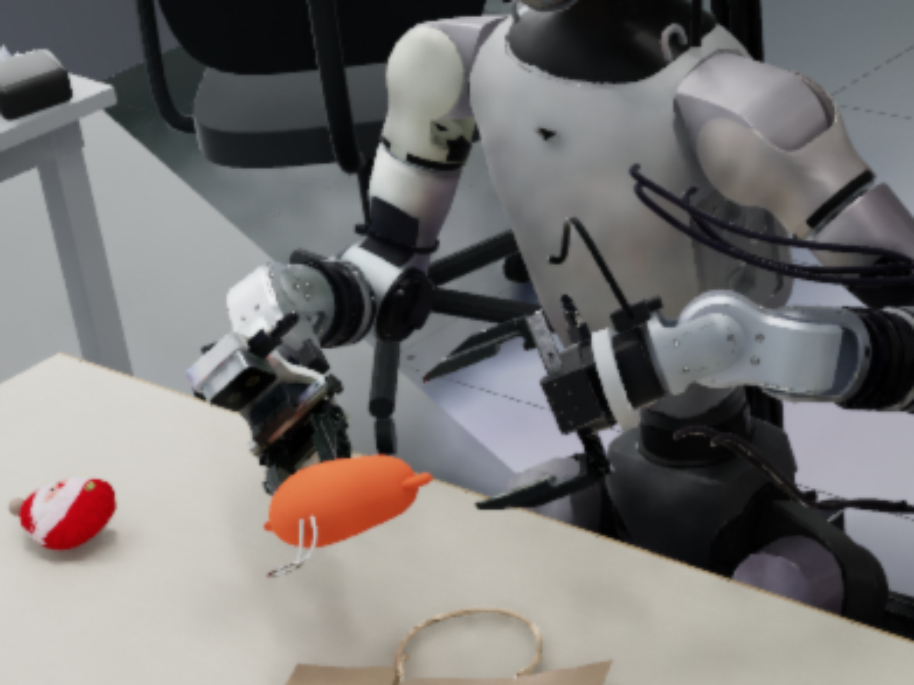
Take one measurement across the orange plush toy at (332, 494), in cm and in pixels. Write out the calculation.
Real size ≈ 5.1 cm
Opposite edges: (317, 465), (354, 535)
Apparent size = √((354 − 317)² + (535 − 465)²) = 79 px
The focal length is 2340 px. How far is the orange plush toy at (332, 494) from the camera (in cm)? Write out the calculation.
Distance from the camera = focal length × real size / apparent size = 2340 × 5.1 / 79 = 151.1 cm
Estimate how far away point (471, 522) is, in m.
1.718
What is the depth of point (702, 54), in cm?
158.9
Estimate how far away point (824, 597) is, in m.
1.780
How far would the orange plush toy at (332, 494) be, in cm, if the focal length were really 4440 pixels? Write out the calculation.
Distance from the camera = focal length × real size / apparent size = 4440 × 5.1 / 79 = 286.6 cm
